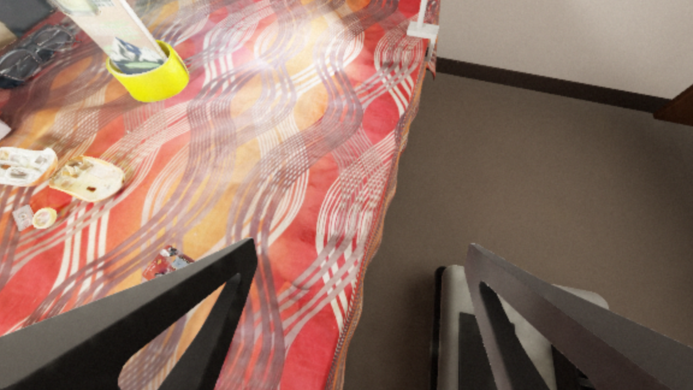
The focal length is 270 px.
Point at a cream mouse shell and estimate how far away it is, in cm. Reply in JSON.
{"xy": [75, 172], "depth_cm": 35.2}
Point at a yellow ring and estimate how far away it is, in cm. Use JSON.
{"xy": [141, 89], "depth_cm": 40.5}
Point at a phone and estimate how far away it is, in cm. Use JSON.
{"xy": [93, 13], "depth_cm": 33.5}
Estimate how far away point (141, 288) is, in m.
0.066
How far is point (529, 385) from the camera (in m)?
0.079
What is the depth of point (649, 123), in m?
1.333
